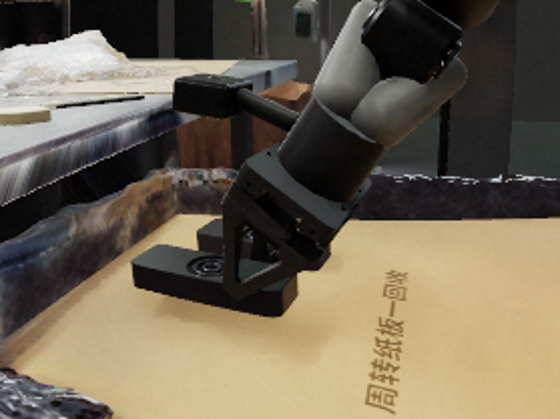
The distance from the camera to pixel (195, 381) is 34 cm.
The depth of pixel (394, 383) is 32 cm.
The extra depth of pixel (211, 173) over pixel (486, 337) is 26 cm.
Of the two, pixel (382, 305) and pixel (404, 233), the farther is pixel (404, 233).
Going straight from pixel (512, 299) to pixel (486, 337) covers 6 cm.
